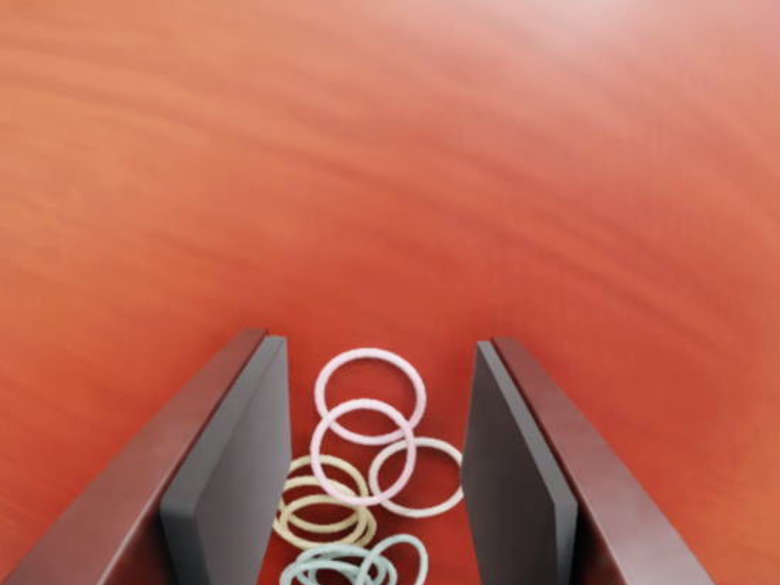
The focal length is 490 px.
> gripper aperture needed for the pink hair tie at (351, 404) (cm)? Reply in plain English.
The width across the pink hair tie at (351, 404) works out to 2.0 centimeters.
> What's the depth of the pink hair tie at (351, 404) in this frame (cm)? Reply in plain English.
The distance from the camera to the pink hair tie at (351, 404) is 8.9 centimeters.
